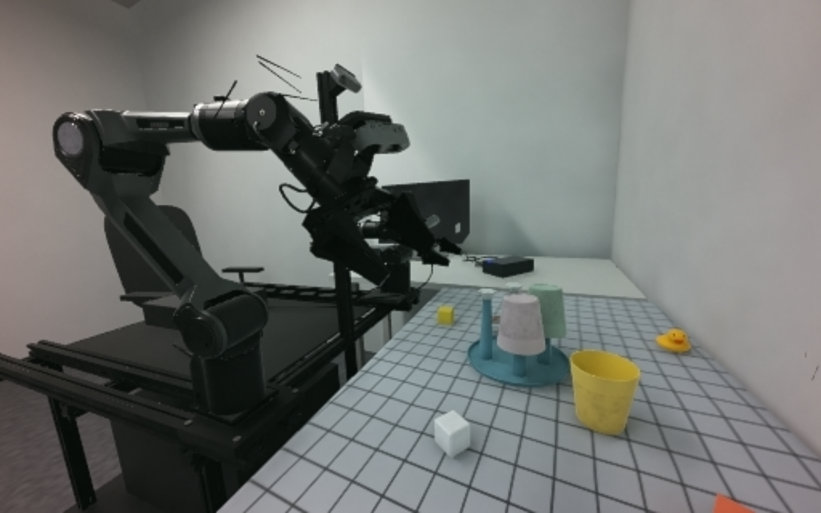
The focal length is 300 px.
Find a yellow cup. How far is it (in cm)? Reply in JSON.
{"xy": [611, 390], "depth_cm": 35.4}
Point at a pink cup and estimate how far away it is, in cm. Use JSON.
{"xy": [526, 327], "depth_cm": 46.3}
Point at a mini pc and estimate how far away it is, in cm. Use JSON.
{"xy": [501, 266], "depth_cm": 118.9}
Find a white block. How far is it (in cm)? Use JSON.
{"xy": [457, 427], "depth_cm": 35.5}
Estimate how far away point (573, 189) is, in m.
1.446
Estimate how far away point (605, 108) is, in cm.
133.7
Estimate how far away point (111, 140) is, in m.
0.360
